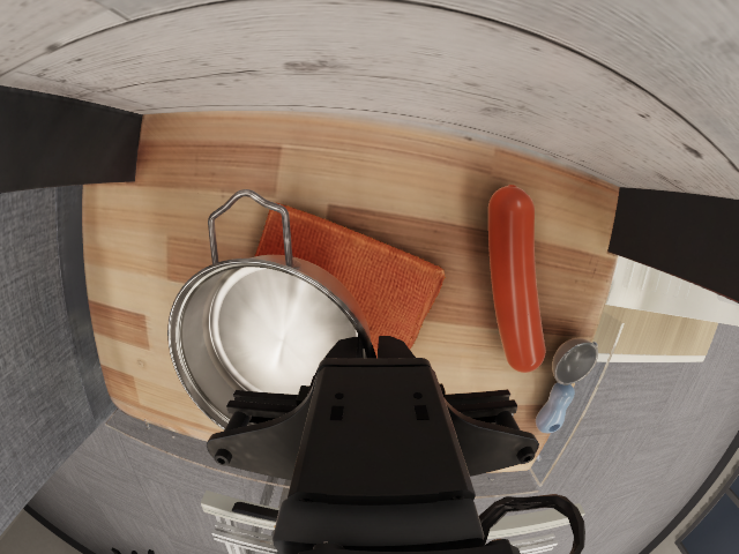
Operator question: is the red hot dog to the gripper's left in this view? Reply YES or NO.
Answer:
NO.
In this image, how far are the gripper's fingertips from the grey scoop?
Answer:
0.156 metres.
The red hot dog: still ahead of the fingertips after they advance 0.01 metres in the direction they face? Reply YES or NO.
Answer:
YES.
